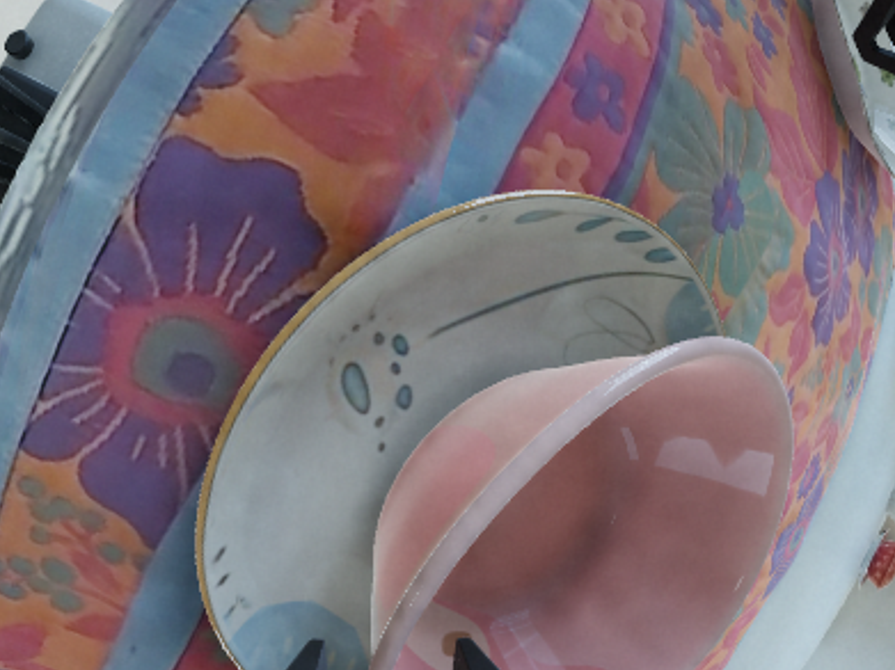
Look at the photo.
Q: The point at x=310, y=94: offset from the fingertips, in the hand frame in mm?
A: left by 22 mm, up by 132 mm, forward by 57 mm
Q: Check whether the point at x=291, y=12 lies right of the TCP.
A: no
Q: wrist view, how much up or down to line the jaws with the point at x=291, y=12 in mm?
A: up by 159 mm
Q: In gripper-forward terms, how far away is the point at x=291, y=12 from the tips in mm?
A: 56 mm
